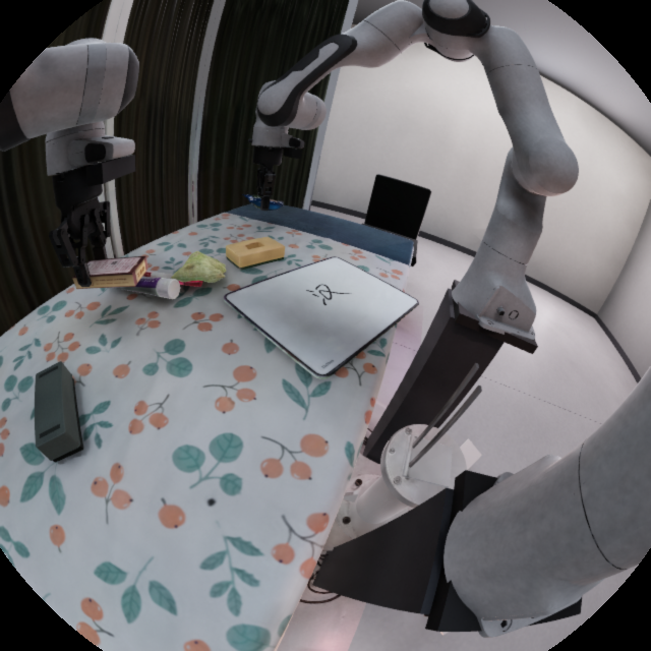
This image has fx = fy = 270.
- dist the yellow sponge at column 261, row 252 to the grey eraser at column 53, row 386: 43 centimeters.
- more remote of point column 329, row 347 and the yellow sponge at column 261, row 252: The yellow sponge at column 261, row 252.
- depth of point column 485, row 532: 14 centimeters.
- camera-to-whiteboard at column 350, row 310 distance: 45 centimeters.
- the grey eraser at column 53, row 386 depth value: 19 centimeters.
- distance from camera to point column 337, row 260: 60 centimeters.
